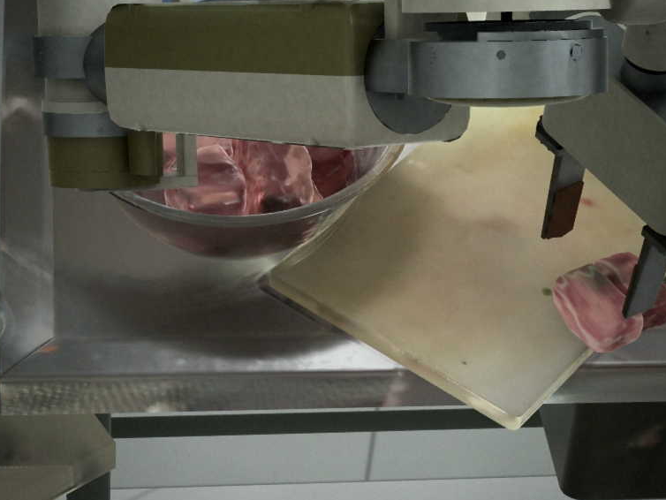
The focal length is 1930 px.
Prompt: Depth-wise, how much farther is the round steel bowl at pixel x=247, y=236 than point x=582, y=26? In feet, please. Leave out the unit.
Response: 2.0

Prompt: Depth-wise, how much farther is point x=562, y=196 than point x=302, y=7? In feet, please. Leave out the unit.
Response: 1.7

Prompt: Depth-wise, how much farther is point x=416, y=195 than point x=654, y=196? In feet, please. Leave out the unit.
Response: 0.8

Prompt: Calculate the distance from point x=582, y=26 to the round steel bowl at pixel x=247, y=236. In feet, please. Leave out the unit.
Response: 2.1

